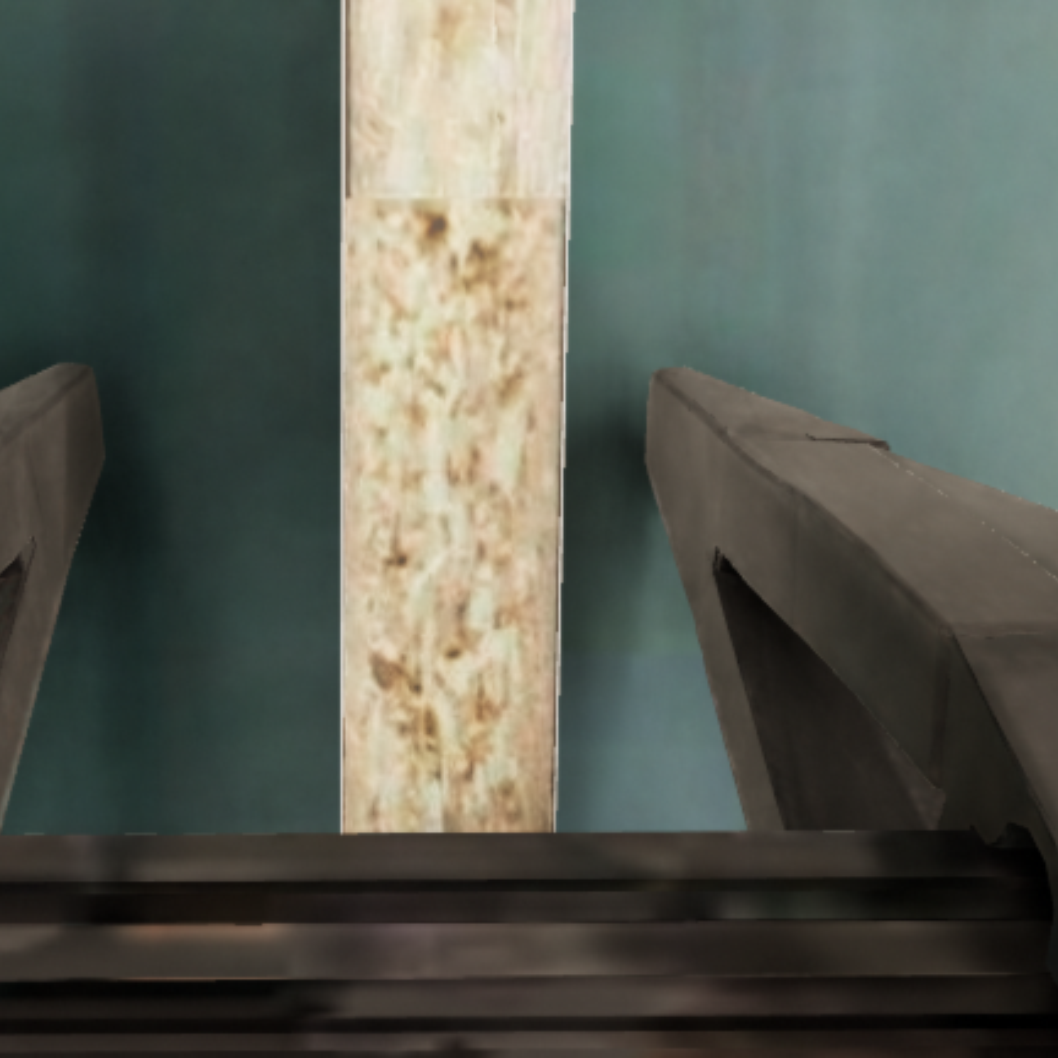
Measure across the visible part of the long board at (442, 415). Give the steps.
Actual span: about 1.6 cm
Edge pixels: (342, 415), (565, 416)
Apparent span = sqrt((565 - 342)^2 + (416 - 415)^2) = 223 px
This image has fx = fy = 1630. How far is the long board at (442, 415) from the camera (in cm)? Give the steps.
Depth = focal length * actual span / apparent span = 1630 * 1.6 / 223 = 11.7 cm
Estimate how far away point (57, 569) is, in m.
0.154
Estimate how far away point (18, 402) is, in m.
0.147
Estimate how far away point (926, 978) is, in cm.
8.4
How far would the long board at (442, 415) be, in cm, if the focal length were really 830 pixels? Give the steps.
Depth = focal length * actual span / apparent span = 830 * 1.6 / 223 = 6.0 cm
